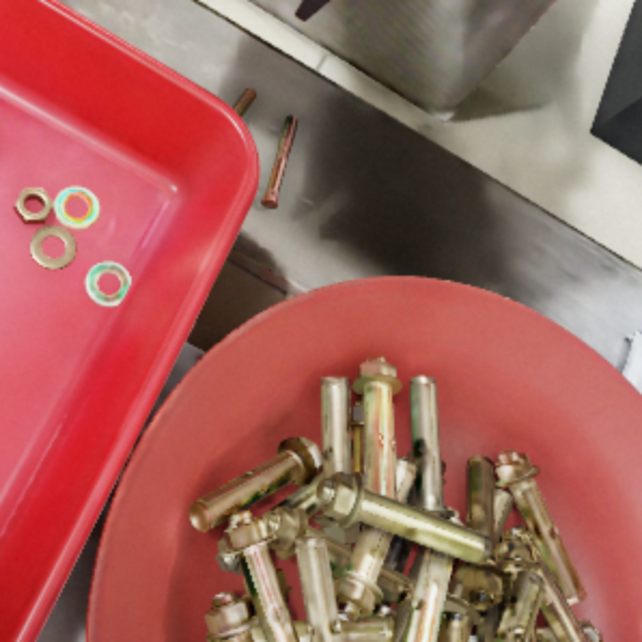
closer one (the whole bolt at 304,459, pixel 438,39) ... The whole bolt at 304,459
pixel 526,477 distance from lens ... 12.8 inches
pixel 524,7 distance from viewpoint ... 20.0 inches
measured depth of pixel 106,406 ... 10.5 inches
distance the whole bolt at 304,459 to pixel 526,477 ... 3.2 inches
